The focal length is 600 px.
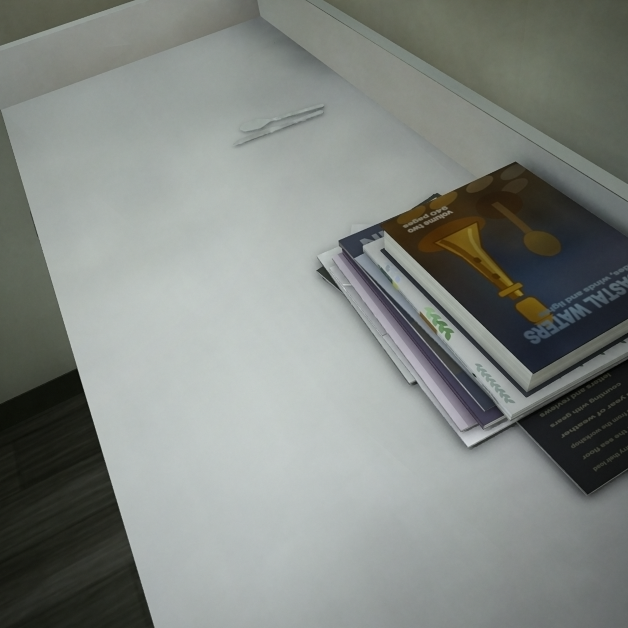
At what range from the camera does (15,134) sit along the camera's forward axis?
1.111 metres

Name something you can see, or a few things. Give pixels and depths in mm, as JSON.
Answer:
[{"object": "blue magazine", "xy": [354, 246], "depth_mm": 710}, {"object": "lilac magazine", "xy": [402, 339], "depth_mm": 627}, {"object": "thick book", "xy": [514, 299], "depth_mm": 565}, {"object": "purple magazine", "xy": [475, 410], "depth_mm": 551}, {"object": "spoon", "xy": [250, 126], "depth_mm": 999}]

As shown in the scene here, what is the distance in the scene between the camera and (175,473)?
58.9cm

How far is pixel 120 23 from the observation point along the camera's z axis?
1.189 metres

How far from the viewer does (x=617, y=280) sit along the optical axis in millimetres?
567

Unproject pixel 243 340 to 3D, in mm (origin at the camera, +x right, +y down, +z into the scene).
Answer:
(-81, 31, 691)

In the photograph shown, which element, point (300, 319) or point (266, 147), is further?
point (266, 147)

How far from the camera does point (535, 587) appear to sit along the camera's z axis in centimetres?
47.4

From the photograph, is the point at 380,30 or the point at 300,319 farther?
the point at 380,30

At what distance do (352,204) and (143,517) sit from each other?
484 millimetres

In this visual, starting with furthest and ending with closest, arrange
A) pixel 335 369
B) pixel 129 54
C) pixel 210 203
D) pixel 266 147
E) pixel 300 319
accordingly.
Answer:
pixel 129 54
pixel 266 147
pixel 210 203
pixel 300 319
pixel 335 369

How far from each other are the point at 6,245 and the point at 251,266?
89.5 cm

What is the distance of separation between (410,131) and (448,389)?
1.624 ft

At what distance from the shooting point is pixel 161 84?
1.158 meters

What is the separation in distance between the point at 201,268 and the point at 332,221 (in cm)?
18.6

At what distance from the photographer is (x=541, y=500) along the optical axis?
51.9cm

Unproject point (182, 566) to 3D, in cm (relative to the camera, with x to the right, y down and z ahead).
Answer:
(-11.6, 22.2, 52.6)

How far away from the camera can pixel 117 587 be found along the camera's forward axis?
138.9cm
